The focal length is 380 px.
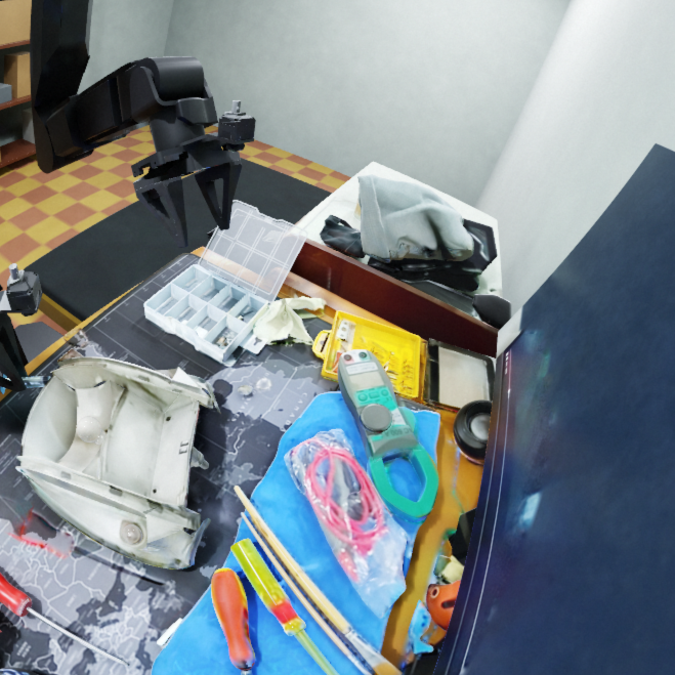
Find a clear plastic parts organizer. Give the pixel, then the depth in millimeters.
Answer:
(261, 257), 527 millimeters

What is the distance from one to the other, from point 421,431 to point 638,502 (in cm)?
25.7

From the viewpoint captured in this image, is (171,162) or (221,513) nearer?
(221,513)

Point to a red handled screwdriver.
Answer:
(24, 601)

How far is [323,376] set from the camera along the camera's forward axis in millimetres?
474

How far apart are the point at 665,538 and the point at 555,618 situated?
2.95 inches

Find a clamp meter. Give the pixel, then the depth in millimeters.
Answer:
(372, 394), 406 millimeters

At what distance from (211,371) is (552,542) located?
382 mm

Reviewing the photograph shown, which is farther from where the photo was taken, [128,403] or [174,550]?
[128,403]

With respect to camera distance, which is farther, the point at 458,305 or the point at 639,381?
the point at 458,305

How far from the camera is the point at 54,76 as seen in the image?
1.169 feet

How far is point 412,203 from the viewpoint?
0.565 m

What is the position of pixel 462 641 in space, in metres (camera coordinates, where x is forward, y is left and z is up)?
(0.196, -0.085, -0.212)

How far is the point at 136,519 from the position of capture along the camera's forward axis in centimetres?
25.8

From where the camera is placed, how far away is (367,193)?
0.560 meters

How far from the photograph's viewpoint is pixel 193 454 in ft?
1.009

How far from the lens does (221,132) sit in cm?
29.4

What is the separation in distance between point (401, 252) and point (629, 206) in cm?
35.8

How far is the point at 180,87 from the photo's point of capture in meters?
0.303

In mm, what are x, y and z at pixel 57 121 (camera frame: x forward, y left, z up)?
(370, 396, 295)
